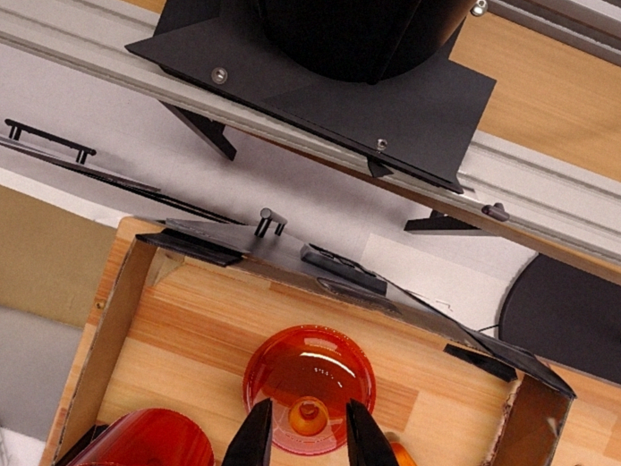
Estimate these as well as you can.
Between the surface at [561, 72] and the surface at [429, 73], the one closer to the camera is the surface at [429, 73].
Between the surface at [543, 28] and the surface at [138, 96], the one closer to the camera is the surface at [543, 28].
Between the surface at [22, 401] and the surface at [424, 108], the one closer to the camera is the surface at [424, 108].
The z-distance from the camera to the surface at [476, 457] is 142 mm.
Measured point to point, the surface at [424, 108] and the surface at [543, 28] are 118 mm apart.
